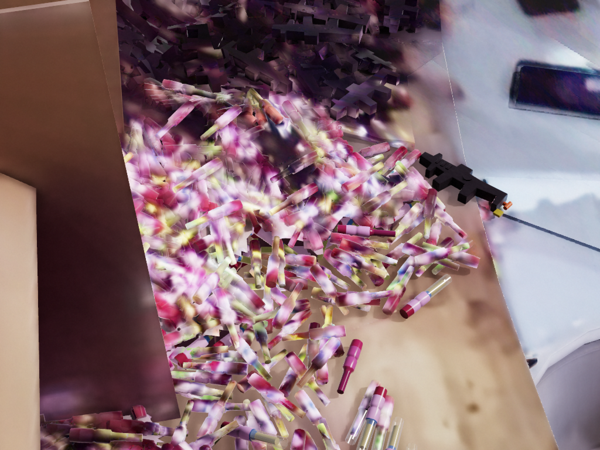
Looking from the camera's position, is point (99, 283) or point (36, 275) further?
point (99, 283)

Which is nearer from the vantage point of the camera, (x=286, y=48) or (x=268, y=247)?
(x=268, y=247)

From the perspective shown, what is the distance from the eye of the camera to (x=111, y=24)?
0.900 metres

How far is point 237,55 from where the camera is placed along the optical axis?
3.830ft

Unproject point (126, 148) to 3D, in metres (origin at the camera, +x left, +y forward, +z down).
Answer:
(0.164, 0.980, -0.072)

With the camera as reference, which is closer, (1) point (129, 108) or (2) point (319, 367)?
(2) point (319, 367)

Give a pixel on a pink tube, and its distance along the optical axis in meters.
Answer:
(322, 282), 0.947 meters

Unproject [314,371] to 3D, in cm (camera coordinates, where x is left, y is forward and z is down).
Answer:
(-1.3, 88.1, 12.5)

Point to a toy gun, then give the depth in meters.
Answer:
(464, 180), 1.069 meters

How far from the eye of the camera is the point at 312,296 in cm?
96.3

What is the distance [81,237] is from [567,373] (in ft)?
1.615

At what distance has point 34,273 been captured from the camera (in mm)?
614

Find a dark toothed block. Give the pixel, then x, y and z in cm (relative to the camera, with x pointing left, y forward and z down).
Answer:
[361, 95], at (-6.8, 114.4, -14.3)

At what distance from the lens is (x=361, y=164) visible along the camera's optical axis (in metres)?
1.045

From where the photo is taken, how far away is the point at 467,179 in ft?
3.504

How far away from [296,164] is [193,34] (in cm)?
22.1

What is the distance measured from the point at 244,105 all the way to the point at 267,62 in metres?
0.129

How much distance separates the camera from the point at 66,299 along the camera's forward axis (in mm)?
745

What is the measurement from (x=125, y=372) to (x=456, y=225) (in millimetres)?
371

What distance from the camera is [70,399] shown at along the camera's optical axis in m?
0.825
